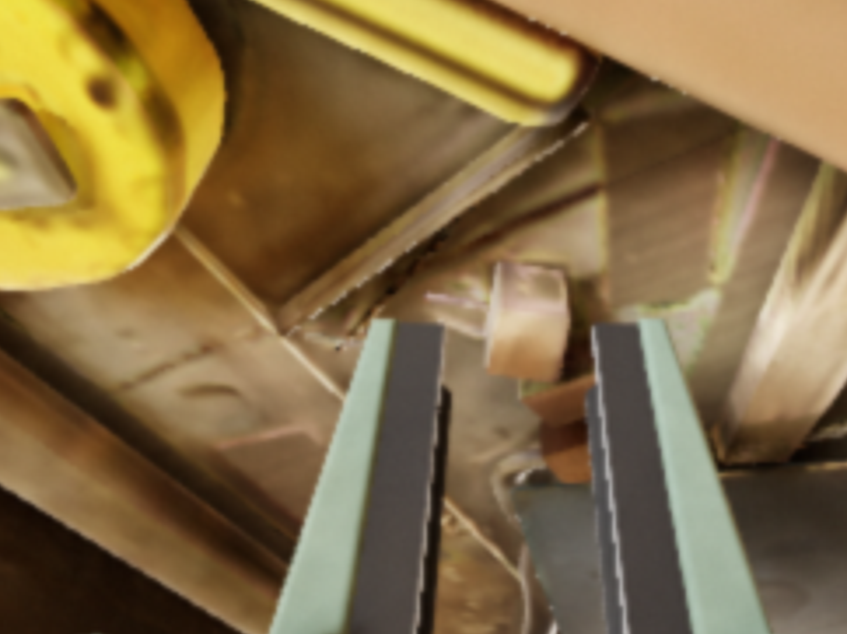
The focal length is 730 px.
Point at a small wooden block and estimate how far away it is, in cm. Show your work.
Location: (533, 327)
Endpoints: (518, 378), (537, 266)
Size in the image = sqrt((537 - 518)^2 + (378 - 266)^2) = 114 px
Real size: about 2.2 cm
Depth = focal length * real size / size in the image = 730 * 2.2 / 114 = 14.1 cm
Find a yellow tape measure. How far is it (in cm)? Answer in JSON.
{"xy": [57, 127], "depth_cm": 9.4}
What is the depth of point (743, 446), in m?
0.166
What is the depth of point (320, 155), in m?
0.125
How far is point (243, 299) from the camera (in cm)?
14.5
